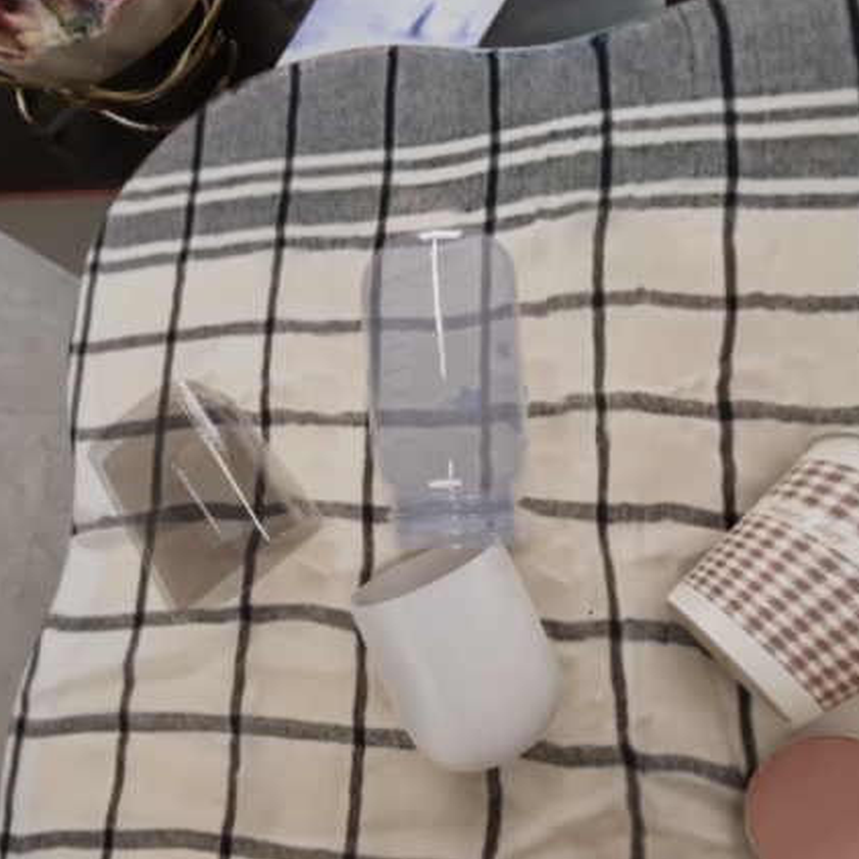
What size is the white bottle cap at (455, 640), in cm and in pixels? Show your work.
Physical span ≈ 8.6 cm
Opposite edges: (417, 555), (510, 760)
Span in the image = √((510 − 417)² + (760 − 555)²) = 225 px
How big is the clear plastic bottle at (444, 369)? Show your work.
Physical span ≈ 12.1 cm
Opposite edges: (434, 226), (458, 548)
Span in the image = √((458 − 434)² + (548 − 226)²) = 323 px
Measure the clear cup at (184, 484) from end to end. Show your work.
Physical span ≈ 10.3 cm
Opposite edges: (128, 410), (258, 581)
Span in the image = √((258 − 128)² + (581 − 410)²) = 215 px
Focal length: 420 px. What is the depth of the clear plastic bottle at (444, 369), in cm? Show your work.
Distance = focal length × physical span / span in the image = 420 × 12.1 / 323 = 15.7 cm
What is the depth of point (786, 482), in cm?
16.4
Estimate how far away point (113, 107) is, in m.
0.341
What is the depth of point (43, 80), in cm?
32.6
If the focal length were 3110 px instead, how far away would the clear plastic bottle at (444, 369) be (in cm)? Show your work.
Distance = focal length × physical span / span in the image = 3110 × 12.1 / 323 = 116.5 cm
